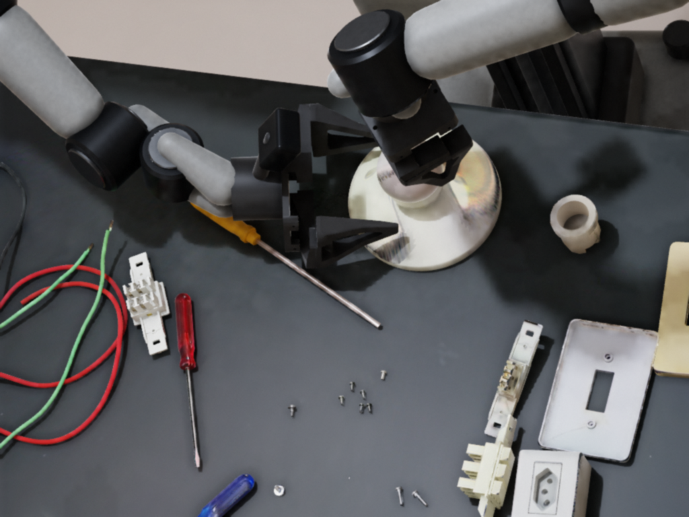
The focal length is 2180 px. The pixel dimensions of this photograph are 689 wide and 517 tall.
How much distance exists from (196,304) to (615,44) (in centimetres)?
72.2

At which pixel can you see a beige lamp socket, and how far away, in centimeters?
(578, 215), 191.9 centimeters

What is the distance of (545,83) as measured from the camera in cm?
240.6

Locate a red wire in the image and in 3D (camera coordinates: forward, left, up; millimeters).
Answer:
[89,421], at (1991, 232, -148)

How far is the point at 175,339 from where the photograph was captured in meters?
2.006

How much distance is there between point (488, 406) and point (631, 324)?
0.143 meters

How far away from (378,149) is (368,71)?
423mm

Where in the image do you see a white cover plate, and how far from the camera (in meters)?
[624,400], 1.852 meters

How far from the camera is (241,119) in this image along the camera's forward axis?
82.08 inches

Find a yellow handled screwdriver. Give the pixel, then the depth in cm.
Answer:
(239, 230), 201.6 cm

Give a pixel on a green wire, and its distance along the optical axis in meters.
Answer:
[17, 431], 2.002 meters

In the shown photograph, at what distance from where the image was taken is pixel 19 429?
2.002 metres

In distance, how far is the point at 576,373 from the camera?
1.875m

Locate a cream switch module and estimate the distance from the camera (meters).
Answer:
(484, 480), 1.827 meters

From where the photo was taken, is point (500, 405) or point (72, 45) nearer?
point (500, 405)

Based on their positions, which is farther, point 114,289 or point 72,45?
point 72,45

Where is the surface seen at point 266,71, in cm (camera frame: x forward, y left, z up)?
(297.6, 10.7, 25.5)

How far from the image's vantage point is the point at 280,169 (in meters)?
1.881

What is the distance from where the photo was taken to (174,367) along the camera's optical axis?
199.4 centimetres

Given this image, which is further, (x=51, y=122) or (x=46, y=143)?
(x=46, y=143)

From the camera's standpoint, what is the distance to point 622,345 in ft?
6.145

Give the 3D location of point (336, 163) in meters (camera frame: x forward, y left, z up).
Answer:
(2.035, 0.008, 0.089)

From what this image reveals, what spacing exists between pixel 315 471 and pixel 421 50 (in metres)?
0.478
